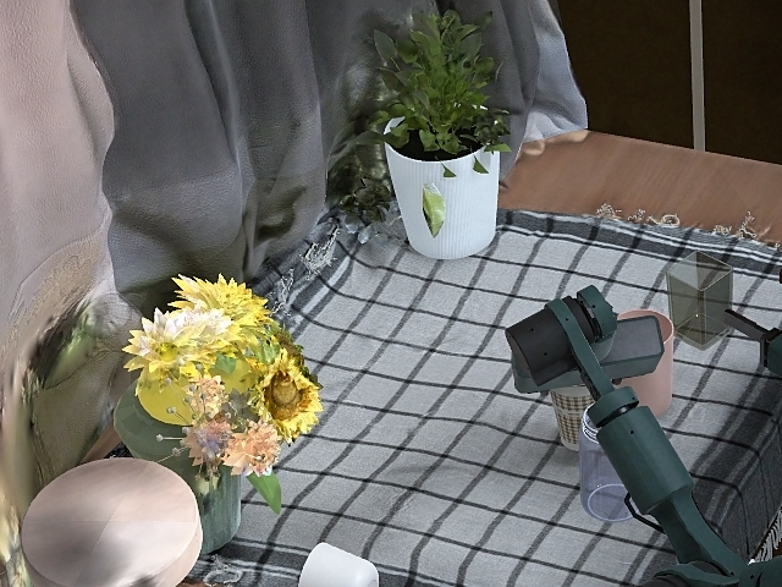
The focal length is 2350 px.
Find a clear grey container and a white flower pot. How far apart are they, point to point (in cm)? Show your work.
Clear grey container: pixel (708, 289), depth ≈ 269.0 cm
White flower pot: pixel (455, 169), depth ≈ 285.0 cm
Offset across the image ≈ 31.5 cm
Depth offset = 285.0 − 269.0 = 16.0 cm
Straight-line distance = √(offset across the image² + depth offset²) = √(31.5² + 16.0²) = 35.3 cm
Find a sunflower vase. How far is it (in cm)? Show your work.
Location: (159, 420)
Opposite edges: (155, 310), (280, 493)
Size in pixels = √((280 − 155)² + (493 − 310)²) = 222 px
Actual size ≈ 24.2 cm
Distance from the camera = focal length × actual size / size in pixels = 2350 × 24.2 / 222 = 256.2 cm
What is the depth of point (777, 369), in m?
2.571
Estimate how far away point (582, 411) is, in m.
2.559
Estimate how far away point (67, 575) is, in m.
2.158
